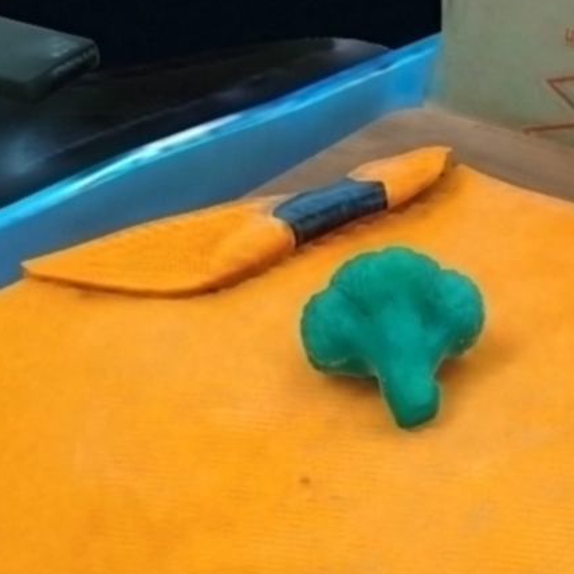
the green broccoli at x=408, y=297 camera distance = 409 millimetres.
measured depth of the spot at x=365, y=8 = 1575 millimetres.
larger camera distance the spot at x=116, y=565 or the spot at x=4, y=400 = The spot at x=4, y=400.
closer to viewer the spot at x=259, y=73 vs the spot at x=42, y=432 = The spot at x=42, y=432.
